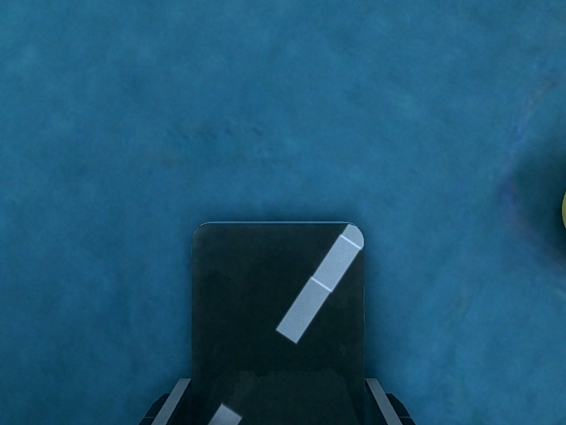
- range pixel column 279, row 300 to the black phone located at column 303, row 301: 0.010 m.
- pixel column 295, row 394 distance from viewpoint: 0.090 m.
- pixel column 258, row 400 depth estimate: 0.090 m.
- pixel column 275, row 258 depth value: 0.091 m.
- the black phone located at column 303, row 301 camera depth: 0.090 m.
